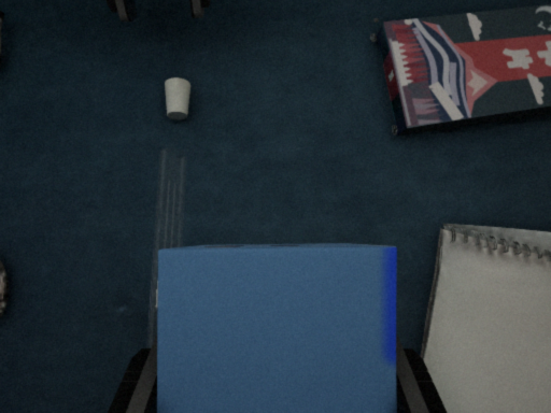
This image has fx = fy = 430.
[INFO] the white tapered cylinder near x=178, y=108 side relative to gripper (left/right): left
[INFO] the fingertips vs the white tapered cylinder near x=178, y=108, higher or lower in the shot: lower
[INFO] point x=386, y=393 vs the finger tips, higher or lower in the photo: lower
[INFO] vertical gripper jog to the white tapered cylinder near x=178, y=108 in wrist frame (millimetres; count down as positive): -55
